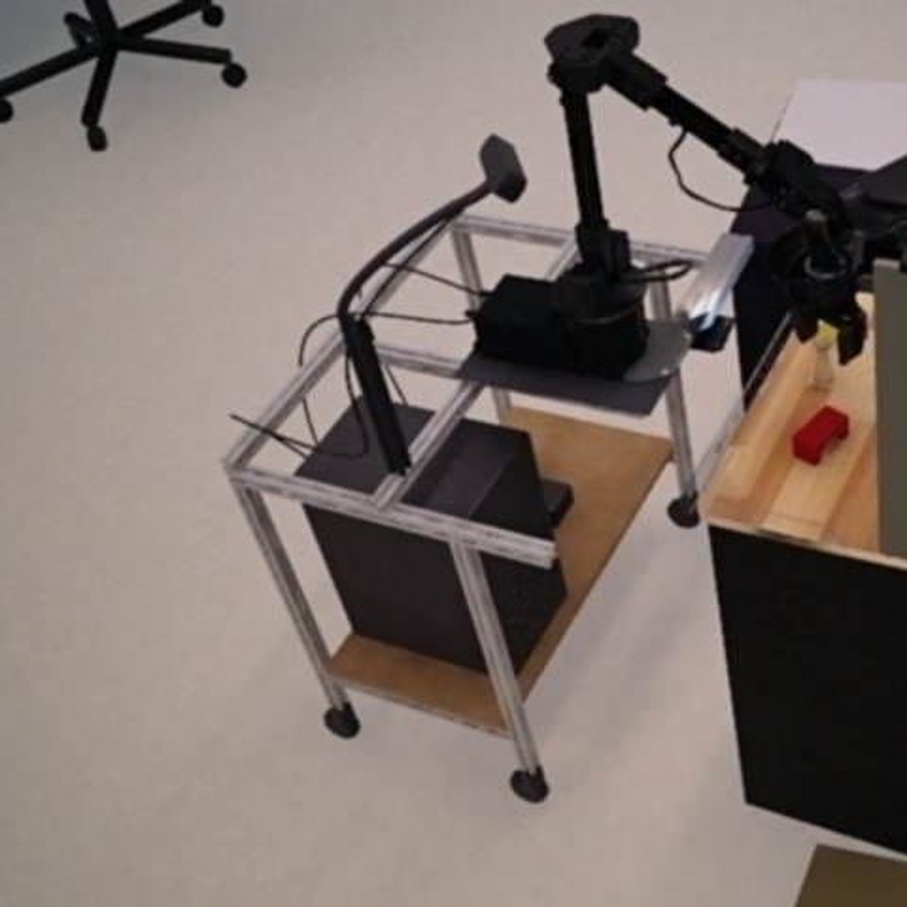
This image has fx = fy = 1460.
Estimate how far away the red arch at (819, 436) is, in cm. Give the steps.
Real size ≈ 6.7 cm
Edge pixels: (797, 457), (843, 414)
Size in pixels = √((843 - 797)² + (457 - 414)²) = 63 px
Depth = focal length · real size / size in pixels = 1460 · 6.7 / 63 = 155.3 cm
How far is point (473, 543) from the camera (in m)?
1.562
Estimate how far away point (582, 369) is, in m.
1.662
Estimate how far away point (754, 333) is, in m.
2.040
